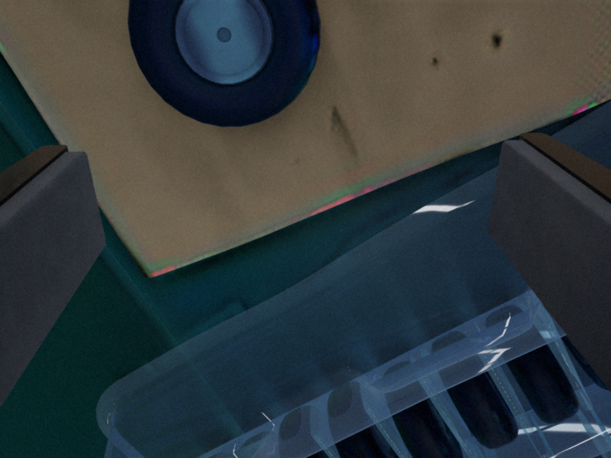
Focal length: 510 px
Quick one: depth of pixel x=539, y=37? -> Approximately 15.8 cm.
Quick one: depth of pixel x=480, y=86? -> Approximately 16.4 cm.
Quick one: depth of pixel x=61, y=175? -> Approximately 7.4 cm.
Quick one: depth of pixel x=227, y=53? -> Approximately 11.7 cm.
